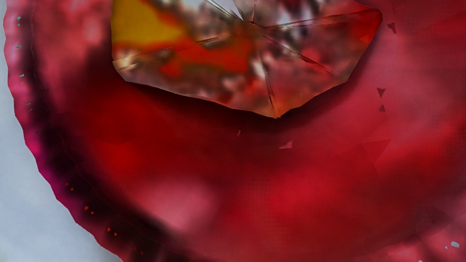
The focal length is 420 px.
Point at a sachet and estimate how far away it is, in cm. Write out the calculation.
Location: (206, 47)
Edge pixels: (112, 0), (357, 63)
Size in the image = √((357 - 112)² + (63 - 0)²) = 253 px
Actual size ≈ 8.5 cm
Distance = focal length · actual size / size in the image = 420 · 8.5 / 253 = 14.1 cm
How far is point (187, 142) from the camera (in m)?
0.14
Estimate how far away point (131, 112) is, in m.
0.14
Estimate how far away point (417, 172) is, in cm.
10.9
